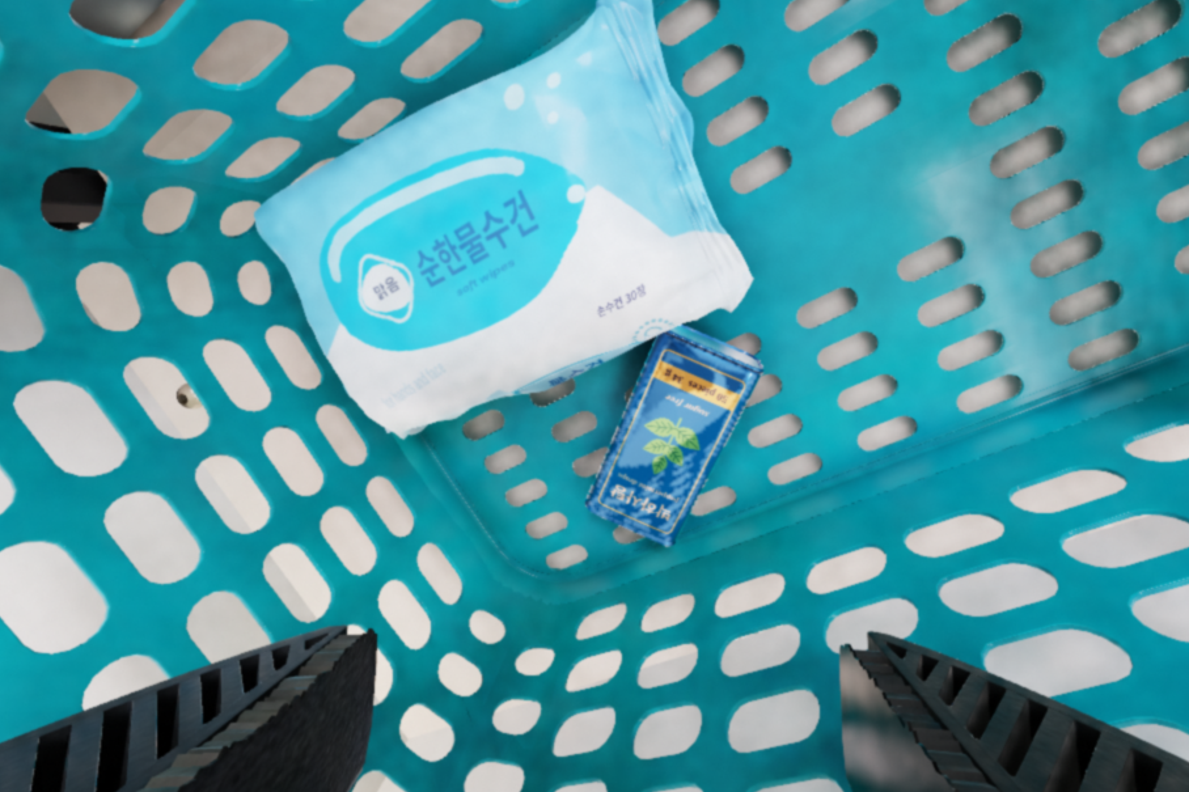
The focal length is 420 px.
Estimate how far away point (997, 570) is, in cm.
16.7
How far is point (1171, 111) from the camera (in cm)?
12.6
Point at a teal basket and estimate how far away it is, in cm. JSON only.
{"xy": [881, 191], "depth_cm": 14.2}
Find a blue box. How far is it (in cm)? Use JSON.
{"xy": [702, 397], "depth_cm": 14.4}
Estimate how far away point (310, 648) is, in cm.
6.4
